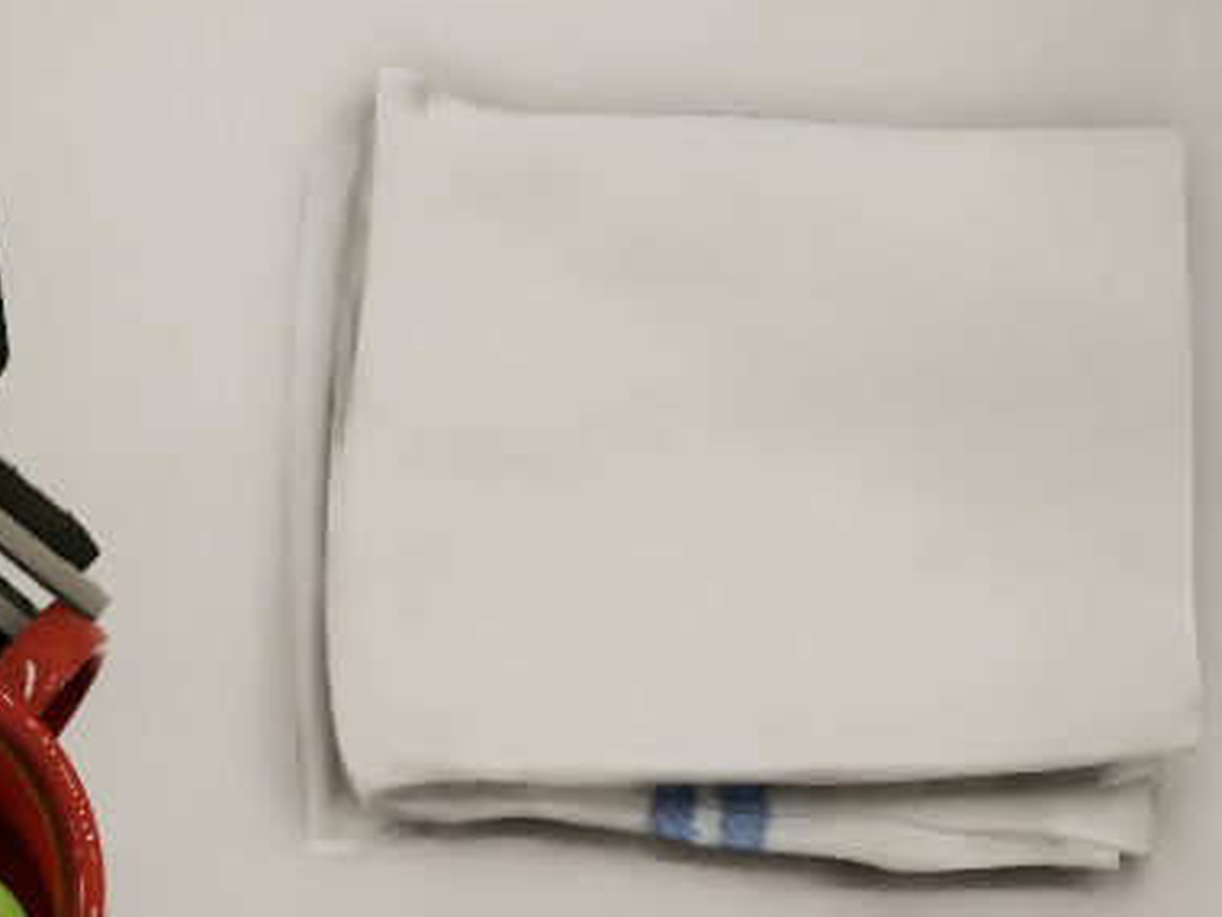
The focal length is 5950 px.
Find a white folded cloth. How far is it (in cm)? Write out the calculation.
Pixel: (757, 352)
Endpoints: (289, 457), (1192, 487)
Size in pixels = sqrt((1192 - 289)^2 + (487 - 457)^2) = 903 px
Physical size: about 17.8 cm
Depth = focal length * physical size / size in pixels = 5950 * 17.8 / 903 = 117.3 cm
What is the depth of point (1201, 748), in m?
1.170
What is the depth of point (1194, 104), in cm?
120.0
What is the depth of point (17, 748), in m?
1.043
